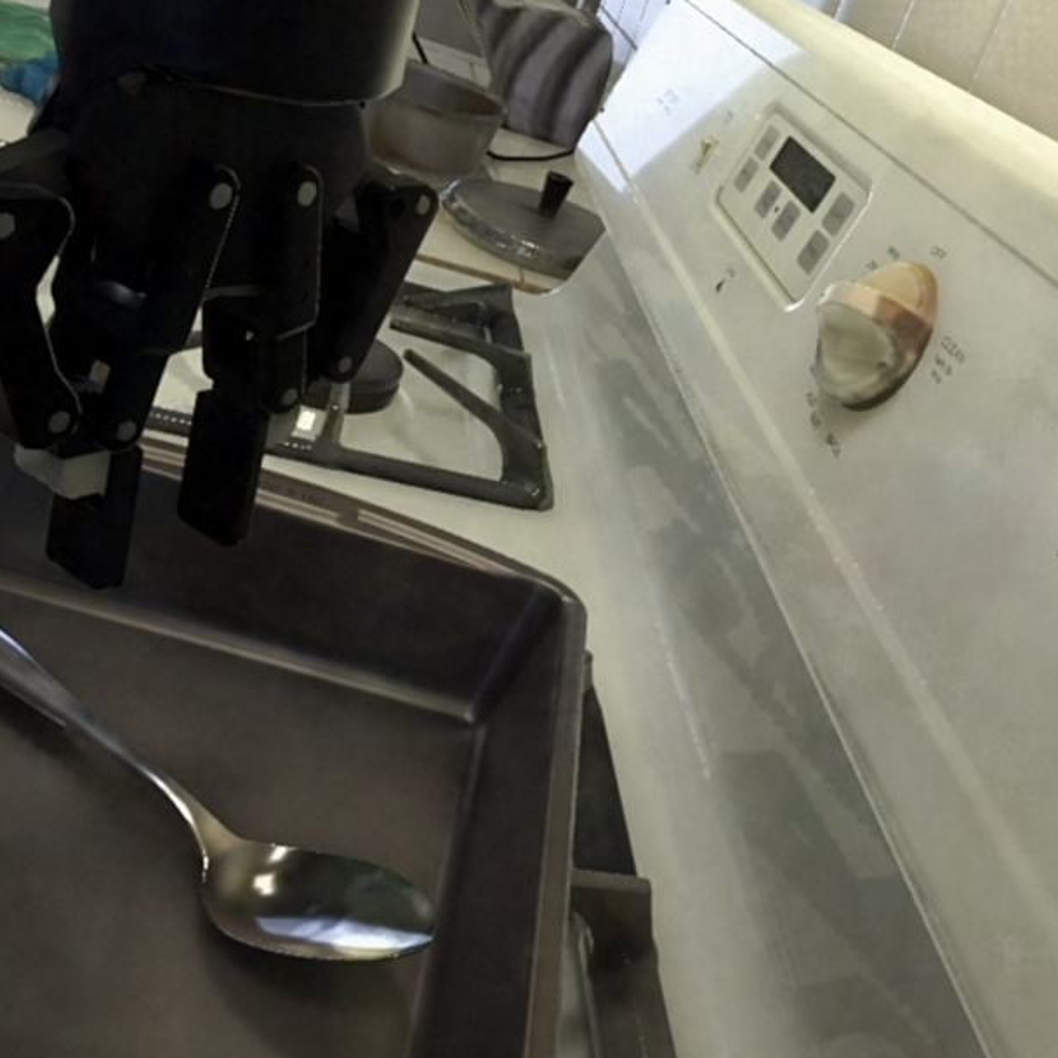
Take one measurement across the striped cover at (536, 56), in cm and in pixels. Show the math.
True size ≈ 12.8 cm
Edges: (490, 73), (609, 31)
Size in pixels = sqrt((609 - 490)^2 + (73 - 31)^2) = 126 px
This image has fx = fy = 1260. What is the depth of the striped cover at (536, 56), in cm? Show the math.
Depth = focal length * true size / size in pixels = 1260 * 12.8 / 126 = 128.0 cm
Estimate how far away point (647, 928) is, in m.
0.384
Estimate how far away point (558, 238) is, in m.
0.944
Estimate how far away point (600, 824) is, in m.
0.431
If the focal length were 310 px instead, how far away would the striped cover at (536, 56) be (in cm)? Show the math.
Depth = focal length * true size / size in pixels = 310 * 12.8 / 126 = 31.5 cm
